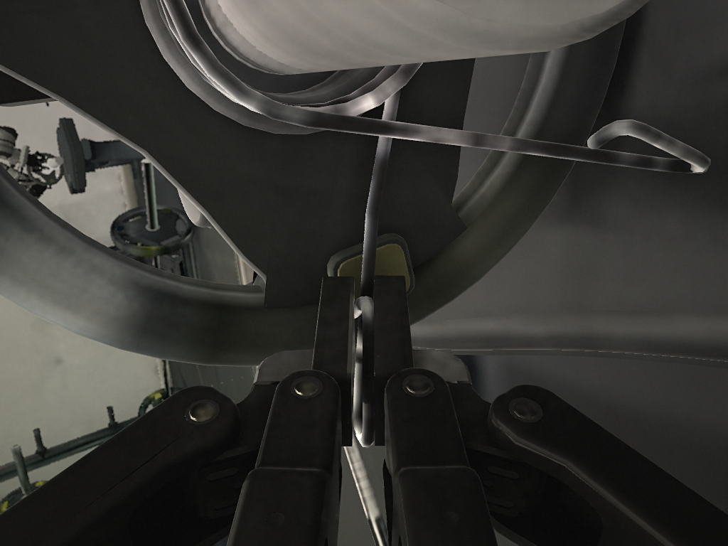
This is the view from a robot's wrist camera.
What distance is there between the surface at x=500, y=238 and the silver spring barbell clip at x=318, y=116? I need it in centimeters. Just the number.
8.1
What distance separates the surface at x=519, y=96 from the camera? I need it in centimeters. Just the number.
18.4
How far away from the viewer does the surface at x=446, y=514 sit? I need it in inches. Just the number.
3.0
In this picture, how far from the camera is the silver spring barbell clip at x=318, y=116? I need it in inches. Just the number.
4.7
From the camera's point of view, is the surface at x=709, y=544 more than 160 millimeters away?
No
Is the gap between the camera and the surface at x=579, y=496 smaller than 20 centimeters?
Yes
